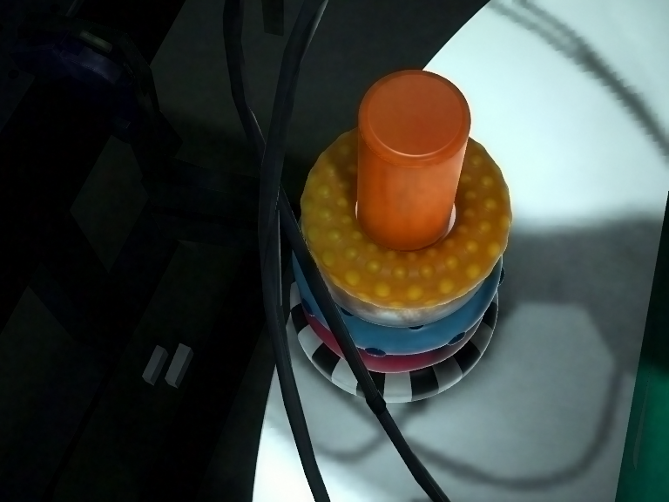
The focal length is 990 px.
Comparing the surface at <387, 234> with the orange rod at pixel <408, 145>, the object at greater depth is the surface at <387, 234>.
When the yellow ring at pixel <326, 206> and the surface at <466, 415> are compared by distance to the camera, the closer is the yellow ring at pixel <326, 206>.
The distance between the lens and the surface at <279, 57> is 179.3 cm.
